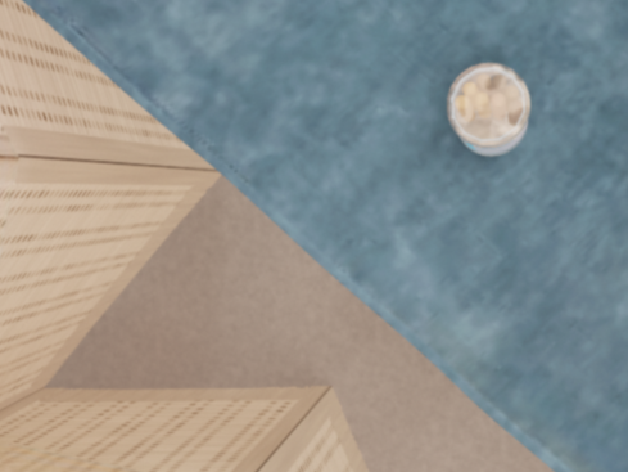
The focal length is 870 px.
What is the depth value of pixel <461, 52>, in centimetres? Number only.

65.3

please estimate depth for pixel <480, 25>
Measure in centimetres. Number only.

64.9

Next, the distance between pixel <333, 90> and pixel <480, 25>. Measure in centimetres. Number only.

12.1

Check: pixel <428, 86> nearer than 35 cm to camera? Write 1 for yes and 0 for no.

0

Tell me the distance from the viewpoint to pixel <400, 198>. Measure in centimetres. Number only.

66.8

What's the range from the camera to pixel <516, 287>, in centimetres? Number only.

65.2

